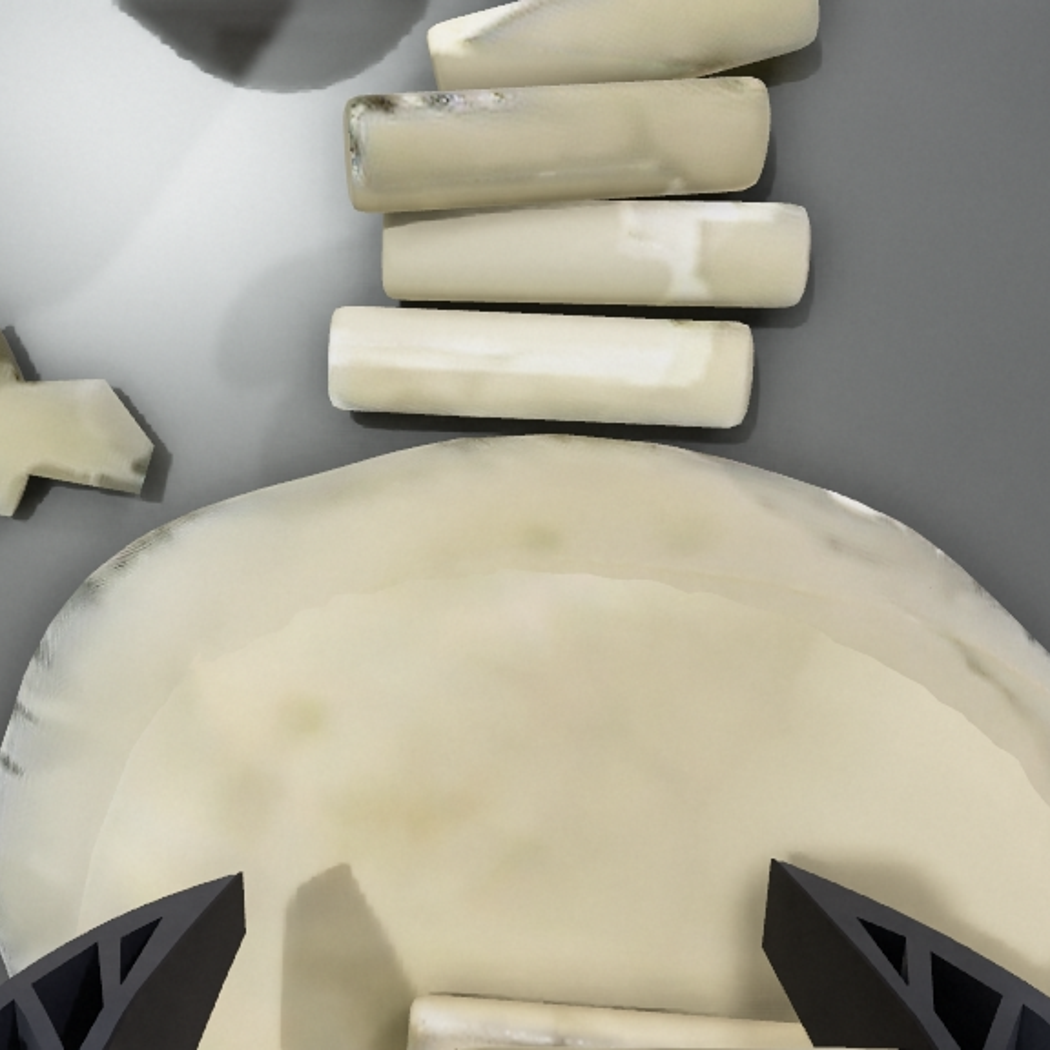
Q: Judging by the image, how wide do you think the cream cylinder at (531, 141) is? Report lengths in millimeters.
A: approximately 20 millimeters
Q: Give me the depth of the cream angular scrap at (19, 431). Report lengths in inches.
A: approximately 8.8 inches
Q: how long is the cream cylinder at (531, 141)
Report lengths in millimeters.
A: approximately 79 millimeters
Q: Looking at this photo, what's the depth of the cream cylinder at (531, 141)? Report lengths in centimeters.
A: approximately 19.9 centimeters
